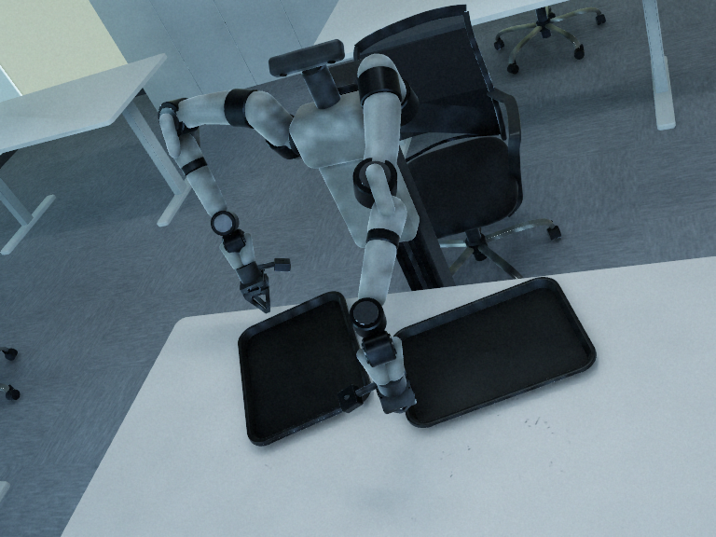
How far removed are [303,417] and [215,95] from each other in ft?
2.53

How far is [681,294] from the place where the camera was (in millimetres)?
1561

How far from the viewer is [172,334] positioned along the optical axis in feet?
7.04

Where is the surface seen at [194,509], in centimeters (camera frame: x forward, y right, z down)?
(162.2, -35.8, 52.7)

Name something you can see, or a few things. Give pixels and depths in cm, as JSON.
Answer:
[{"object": "black tray", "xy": [480, 369], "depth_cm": 160.8}, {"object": "office chair", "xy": [448, 103], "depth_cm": 281.3}]

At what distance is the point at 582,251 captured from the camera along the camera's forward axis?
9.311 ft

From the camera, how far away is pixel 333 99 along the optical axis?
167.7cm

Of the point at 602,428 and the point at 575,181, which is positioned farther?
the point at 575,181

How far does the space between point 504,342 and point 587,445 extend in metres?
0.32

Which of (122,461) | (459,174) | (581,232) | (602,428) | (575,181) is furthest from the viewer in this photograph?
(575,181)

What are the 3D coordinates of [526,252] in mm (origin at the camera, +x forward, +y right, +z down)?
(2953, 670, -65)

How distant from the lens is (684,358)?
1441 millimetres

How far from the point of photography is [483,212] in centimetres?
250.5

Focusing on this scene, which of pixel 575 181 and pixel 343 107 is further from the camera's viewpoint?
pixel 575 181

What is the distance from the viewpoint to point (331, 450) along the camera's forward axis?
63.02 inches

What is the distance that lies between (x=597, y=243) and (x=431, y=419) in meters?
1.55

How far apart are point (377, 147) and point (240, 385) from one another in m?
0.74

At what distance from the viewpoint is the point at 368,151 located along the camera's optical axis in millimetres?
1488
